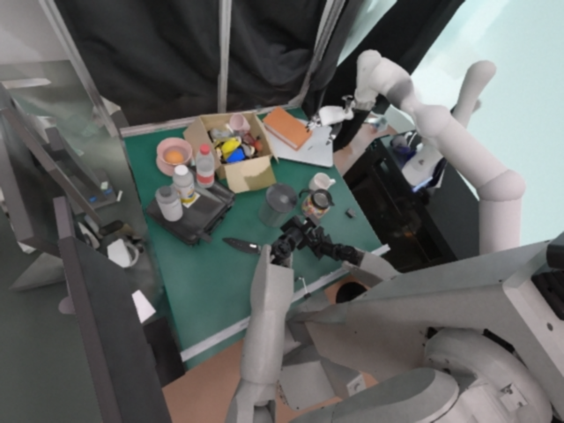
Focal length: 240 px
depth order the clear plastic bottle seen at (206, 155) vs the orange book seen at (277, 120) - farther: The orange book
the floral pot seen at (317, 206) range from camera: 1067 millimeters
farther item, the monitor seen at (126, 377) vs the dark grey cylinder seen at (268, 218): The dark grey cylinder
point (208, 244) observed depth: 993 millimeters
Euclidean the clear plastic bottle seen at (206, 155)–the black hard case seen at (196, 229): 271 millimeters
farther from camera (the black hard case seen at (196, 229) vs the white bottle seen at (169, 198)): The black hard case
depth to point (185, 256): 953 millimeters
